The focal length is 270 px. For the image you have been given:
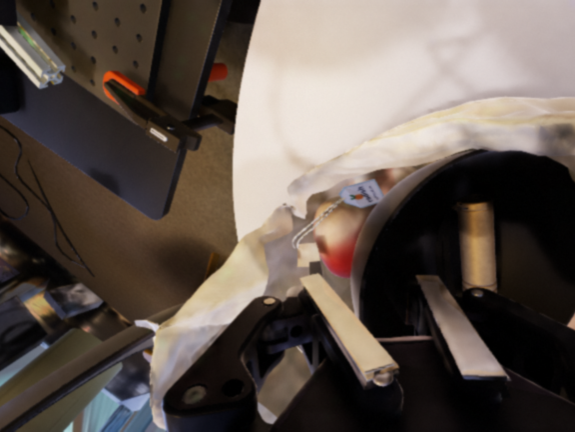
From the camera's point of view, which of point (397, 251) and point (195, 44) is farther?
point (195, 44)

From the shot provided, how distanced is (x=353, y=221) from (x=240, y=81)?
98.3cm

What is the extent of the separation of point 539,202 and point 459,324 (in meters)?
0.168

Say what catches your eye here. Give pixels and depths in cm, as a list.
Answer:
- small torch (483,224): 18.6 cm

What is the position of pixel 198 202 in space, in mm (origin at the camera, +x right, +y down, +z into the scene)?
(-447, -68, 1435)

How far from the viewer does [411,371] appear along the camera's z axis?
0.079 meters

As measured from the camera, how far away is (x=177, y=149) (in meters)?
0.270

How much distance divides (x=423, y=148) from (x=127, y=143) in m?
0.366

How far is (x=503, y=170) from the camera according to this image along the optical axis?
175 mm

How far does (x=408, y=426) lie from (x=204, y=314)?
0.142 meters

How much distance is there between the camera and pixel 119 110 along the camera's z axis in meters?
0.331

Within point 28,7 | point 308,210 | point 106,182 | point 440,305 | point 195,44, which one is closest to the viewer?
point 440,305

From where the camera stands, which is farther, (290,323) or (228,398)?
(290,323)

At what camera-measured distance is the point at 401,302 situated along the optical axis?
136 mm

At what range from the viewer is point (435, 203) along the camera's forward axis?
0.687 feet

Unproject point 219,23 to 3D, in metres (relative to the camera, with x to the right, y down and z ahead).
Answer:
(-0.061, -0.176, 0.256)

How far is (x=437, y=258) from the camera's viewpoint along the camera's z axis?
0.207 m

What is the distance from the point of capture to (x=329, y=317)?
3.52 inches
